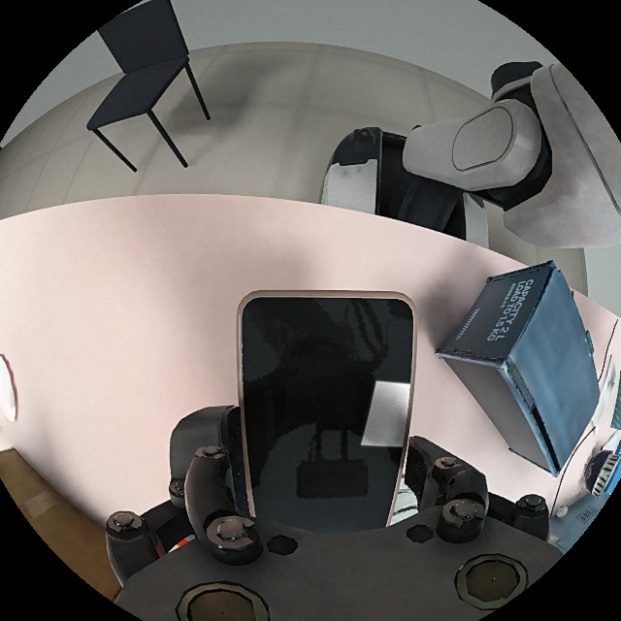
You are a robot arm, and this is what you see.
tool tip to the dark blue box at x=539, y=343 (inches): 6.6
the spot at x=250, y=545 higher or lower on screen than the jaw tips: lower
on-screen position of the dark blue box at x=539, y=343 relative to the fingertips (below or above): above
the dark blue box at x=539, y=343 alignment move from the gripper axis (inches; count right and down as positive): [6.3, -1.9]
